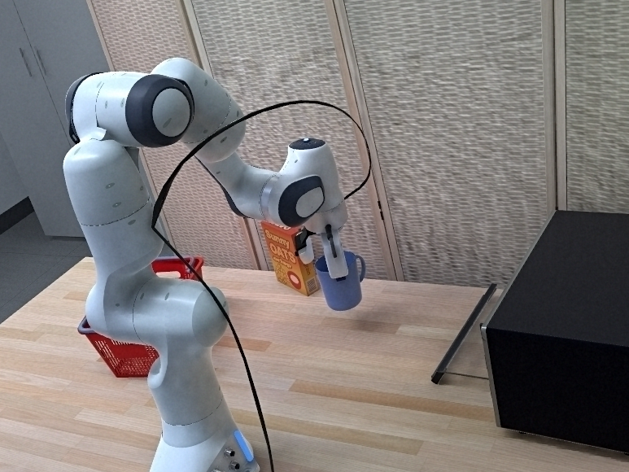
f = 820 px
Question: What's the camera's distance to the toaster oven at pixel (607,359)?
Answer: Approximately 1.20 metres.

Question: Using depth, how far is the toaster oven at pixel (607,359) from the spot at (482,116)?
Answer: Approximately 0.61 metres.

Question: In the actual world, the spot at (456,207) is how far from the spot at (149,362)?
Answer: Approximately 0.74 metres.

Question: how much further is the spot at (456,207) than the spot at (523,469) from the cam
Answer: Approximately 0.44 metres.

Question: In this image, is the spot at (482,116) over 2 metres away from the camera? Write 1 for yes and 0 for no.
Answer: 0

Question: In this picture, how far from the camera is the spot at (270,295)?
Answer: Approximately 1.98 metres.

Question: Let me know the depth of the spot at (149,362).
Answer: Approximately 1.76 metres.

